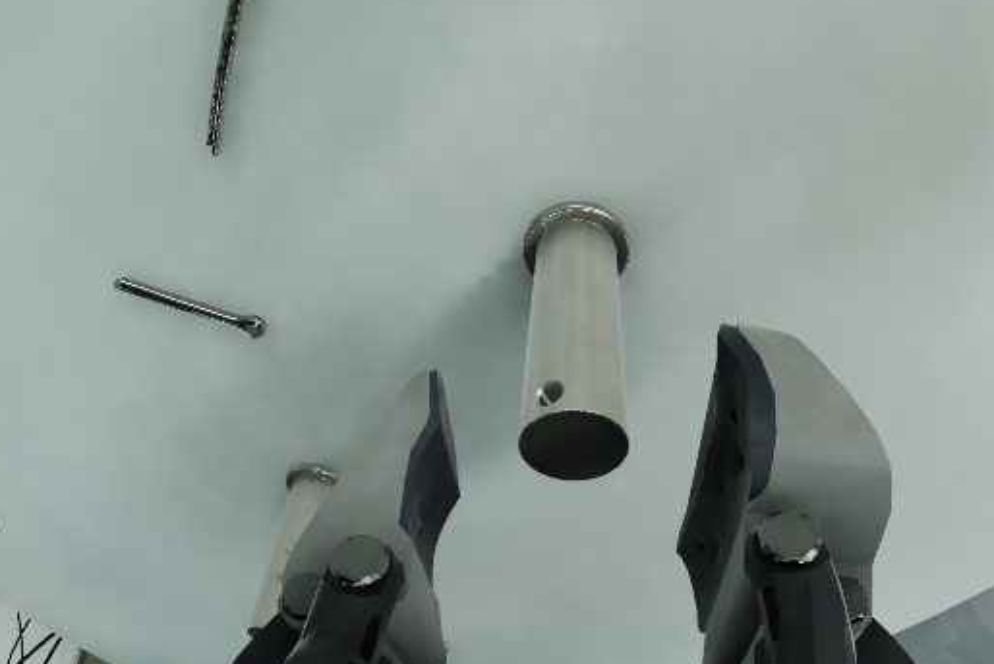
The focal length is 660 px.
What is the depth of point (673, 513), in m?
0.237
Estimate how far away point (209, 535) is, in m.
0.254
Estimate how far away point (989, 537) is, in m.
0.266
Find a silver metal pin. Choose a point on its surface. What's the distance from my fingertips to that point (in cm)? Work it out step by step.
Where the fingertips would meet: at (571, 382), depth ≈ 12.8 cm
Silver metal pin: at (557, 378), depth ≈ 11.4 cm
Ahead = object depth - fingertip depth = 11.4 - 12.8 = -1.4 cm
Right of the fingertips ≈ -0.2 cm
Down from the fingertips ≈ -0.2 cm
Straight-line distance = sqrt(ahead^2 + right^2 + down^2) = sqrt((-1.4)^2 + (-0.2)^2 + (-0.2)^2) = 1.4 cm
